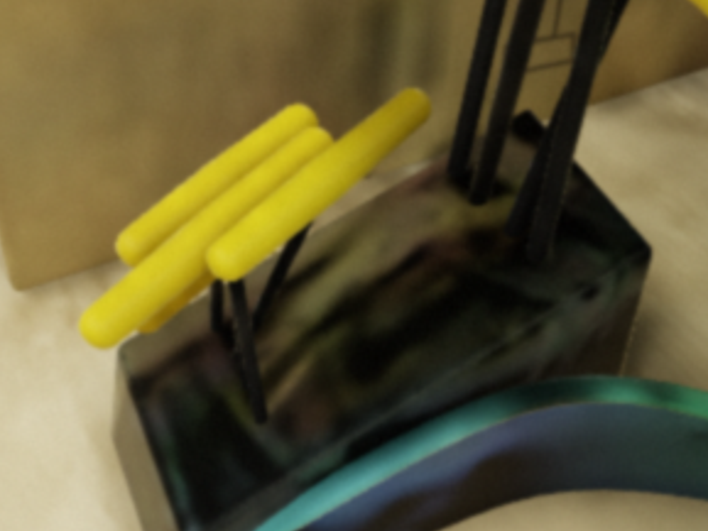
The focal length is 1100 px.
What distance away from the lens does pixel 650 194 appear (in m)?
0.467

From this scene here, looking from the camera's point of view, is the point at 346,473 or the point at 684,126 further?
the point at 684,126

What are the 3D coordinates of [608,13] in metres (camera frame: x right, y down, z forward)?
(0.067, -0.066, 0.284)

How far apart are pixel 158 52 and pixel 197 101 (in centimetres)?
2.6

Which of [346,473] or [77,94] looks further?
[77,94]

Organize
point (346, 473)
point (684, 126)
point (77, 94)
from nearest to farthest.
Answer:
point (346, 473) → point (77, 94) → point (684, 126)

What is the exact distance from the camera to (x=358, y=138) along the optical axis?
278mm

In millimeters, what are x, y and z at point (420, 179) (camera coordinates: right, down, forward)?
(22, -29, 369)

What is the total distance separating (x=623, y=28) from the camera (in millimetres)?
484

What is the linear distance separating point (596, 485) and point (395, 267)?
98mm

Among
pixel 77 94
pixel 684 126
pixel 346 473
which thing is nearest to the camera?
pixel 346 473

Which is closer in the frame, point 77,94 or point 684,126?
point 77,94

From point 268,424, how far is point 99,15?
5.50 inches

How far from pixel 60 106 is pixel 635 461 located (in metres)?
0.218

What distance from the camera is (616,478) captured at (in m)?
0.351

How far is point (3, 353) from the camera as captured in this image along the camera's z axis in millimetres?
392

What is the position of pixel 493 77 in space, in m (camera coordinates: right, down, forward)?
(0.059, -0.080, 0.462)

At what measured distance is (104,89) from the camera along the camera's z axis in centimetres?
37.3

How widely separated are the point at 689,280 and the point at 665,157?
7.9cm

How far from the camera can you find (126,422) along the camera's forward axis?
1.123ft

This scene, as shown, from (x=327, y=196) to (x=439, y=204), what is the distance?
3.74 inches

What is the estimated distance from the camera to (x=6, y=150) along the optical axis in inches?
14.56

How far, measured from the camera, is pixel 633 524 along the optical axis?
13.65 inches
